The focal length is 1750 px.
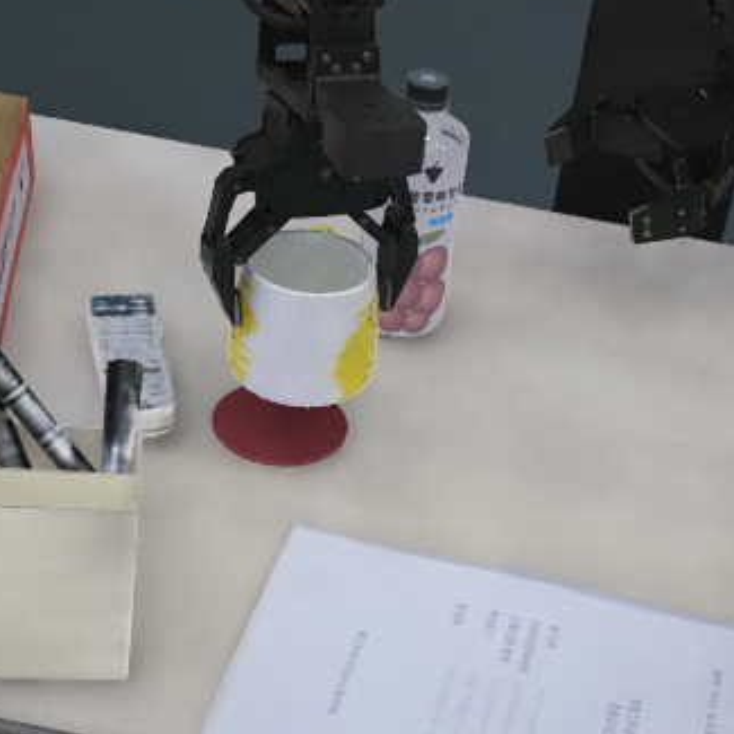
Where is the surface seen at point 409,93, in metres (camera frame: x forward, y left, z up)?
(1.186, -0.029, 0.184)

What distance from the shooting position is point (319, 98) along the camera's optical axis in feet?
3.218

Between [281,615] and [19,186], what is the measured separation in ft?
1.520

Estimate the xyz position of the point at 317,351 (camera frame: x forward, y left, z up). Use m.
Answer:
(1.070, 0.030, 0.010)

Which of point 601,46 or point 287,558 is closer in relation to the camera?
point 287,558

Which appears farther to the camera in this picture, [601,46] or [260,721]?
[601,46]

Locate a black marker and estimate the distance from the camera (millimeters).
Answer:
(127,409), 1042 millimeters

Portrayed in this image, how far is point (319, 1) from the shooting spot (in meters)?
0.972

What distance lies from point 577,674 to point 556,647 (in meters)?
0.024

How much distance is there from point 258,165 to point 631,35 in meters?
0.588

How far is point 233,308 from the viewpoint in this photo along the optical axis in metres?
1.069

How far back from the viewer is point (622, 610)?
1.051 m

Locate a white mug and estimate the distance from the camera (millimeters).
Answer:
[321,269], 1137 millimeters

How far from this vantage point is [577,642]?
3.365ft

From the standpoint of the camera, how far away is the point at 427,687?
0.982 metres

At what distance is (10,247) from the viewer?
127.3cm

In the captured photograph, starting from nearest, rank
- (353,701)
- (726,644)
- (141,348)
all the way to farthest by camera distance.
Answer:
(353,701)
(726,644)
(141,348)

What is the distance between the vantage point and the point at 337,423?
3.860ft

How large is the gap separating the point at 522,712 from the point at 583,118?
497 mm
